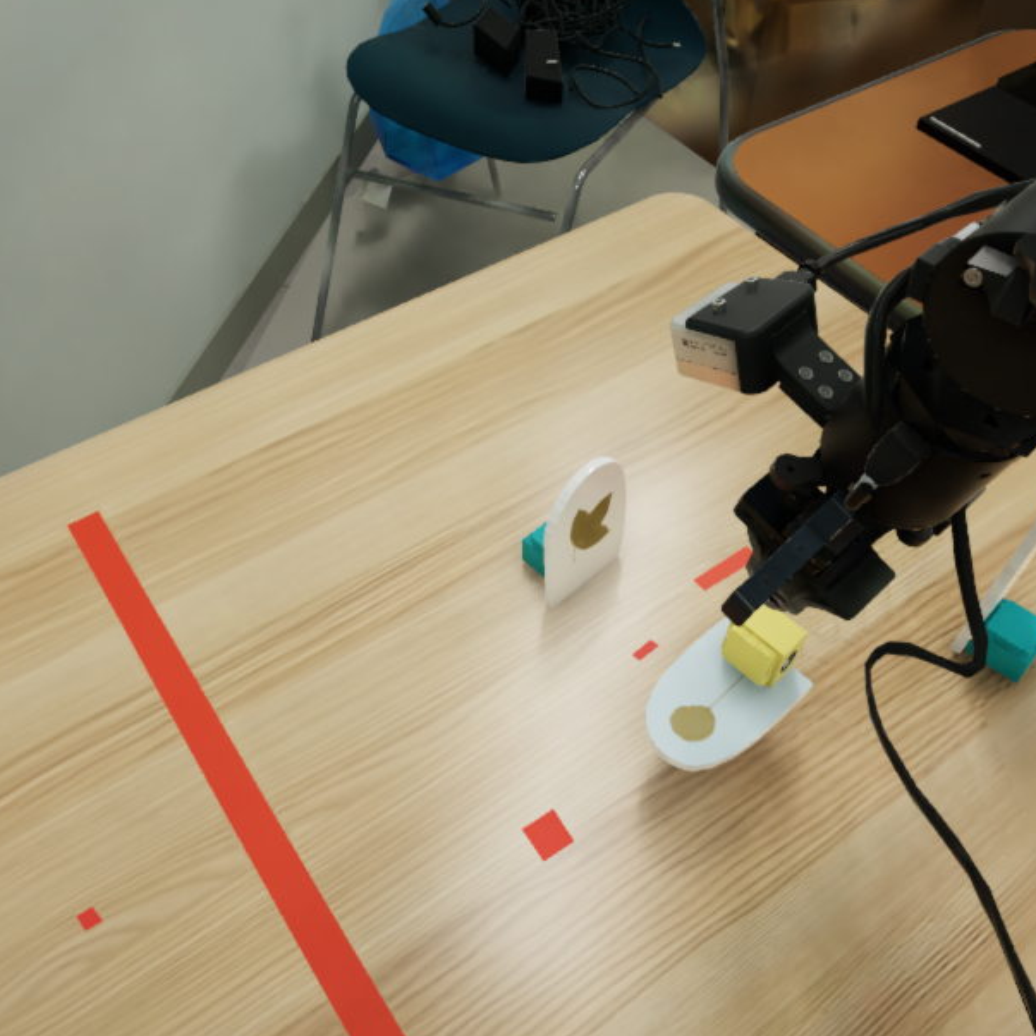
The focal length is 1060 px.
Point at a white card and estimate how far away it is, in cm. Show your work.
Position in the image: (744, 701)
Opposite edges: (658, 753), (798, 625)
Size in the image = √((798 - 658)² + (753 - 625)²) = 190 px
Real size ≈ 9.2 cm
Depth = focal length · real size / size in the image = 1060 · 9.2 / 190 = 51.3 cm
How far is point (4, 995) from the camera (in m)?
0.478
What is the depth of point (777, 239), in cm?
84.8
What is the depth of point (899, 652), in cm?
38.7
